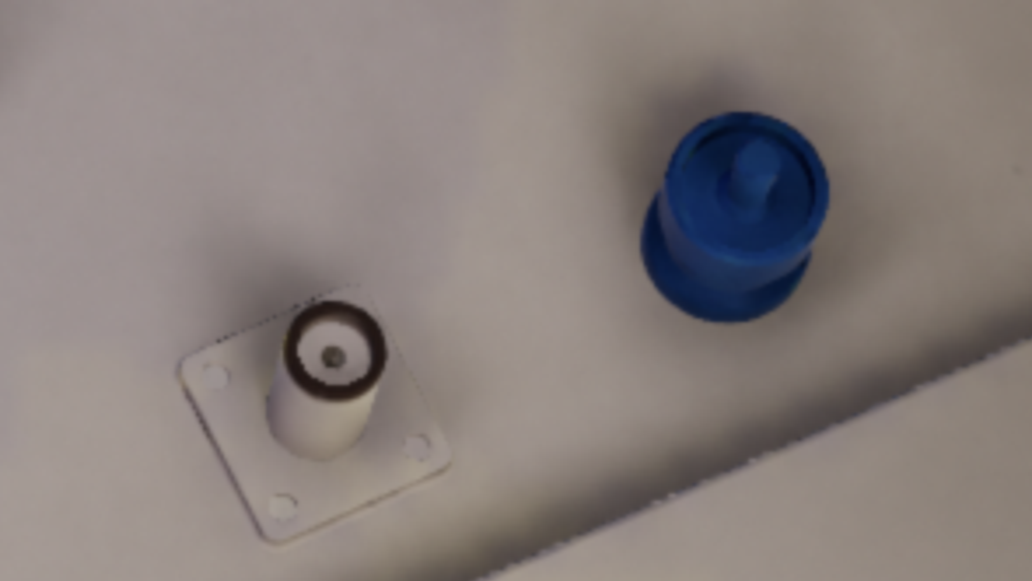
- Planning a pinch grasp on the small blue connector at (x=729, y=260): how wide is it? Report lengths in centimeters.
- 1.4 centimeters.
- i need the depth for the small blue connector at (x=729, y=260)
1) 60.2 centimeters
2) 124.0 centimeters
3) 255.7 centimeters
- 1
